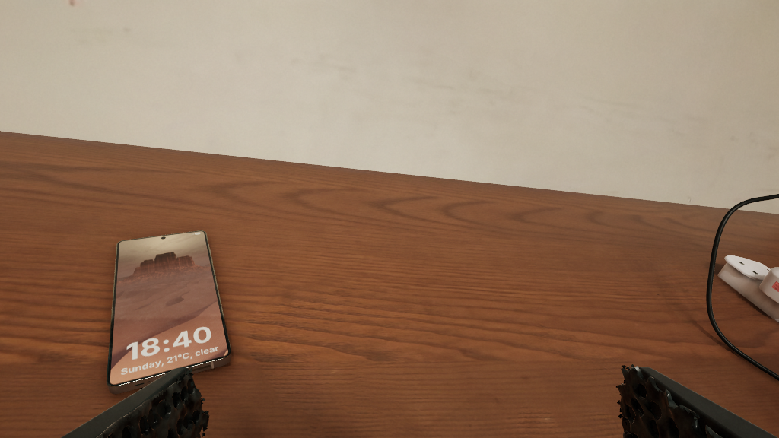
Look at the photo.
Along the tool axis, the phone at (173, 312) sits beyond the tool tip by 18.6 cm.
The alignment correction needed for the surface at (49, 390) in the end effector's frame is 21.7 cm to the left and 12.4 cm down.
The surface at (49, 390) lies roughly 27.7 cm from the fingertips.
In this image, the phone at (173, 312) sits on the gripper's left.
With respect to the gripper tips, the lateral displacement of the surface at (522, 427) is 8.7 cm to the right.
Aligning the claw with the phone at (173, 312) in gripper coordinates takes 17.3 cm to the left and 11.4 cm down.
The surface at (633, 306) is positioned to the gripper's right.
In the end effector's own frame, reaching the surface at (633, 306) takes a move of 25.5 cm to the right, 19.2 cm down and 31.3 cm forward.
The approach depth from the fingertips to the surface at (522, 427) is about 14.6 cm.
